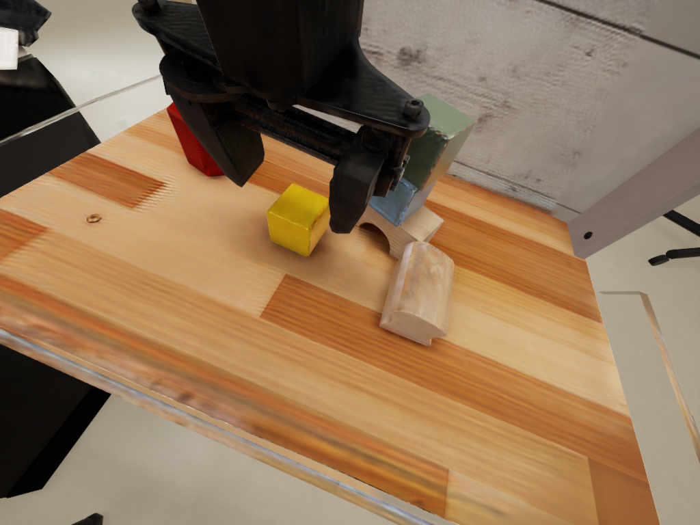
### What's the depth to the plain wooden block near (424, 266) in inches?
5 in.

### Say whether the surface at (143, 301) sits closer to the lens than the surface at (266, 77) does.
No.

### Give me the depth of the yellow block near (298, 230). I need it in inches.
6 in.

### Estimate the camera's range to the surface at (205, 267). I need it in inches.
6 in.

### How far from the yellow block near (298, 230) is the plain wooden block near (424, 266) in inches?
3 in.

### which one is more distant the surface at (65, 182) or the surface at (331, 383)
The surface at (65, 182).

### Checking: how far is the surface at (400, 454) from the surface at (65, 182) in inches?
10 in.

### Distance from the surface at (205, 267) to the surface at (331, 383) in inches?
4 in.

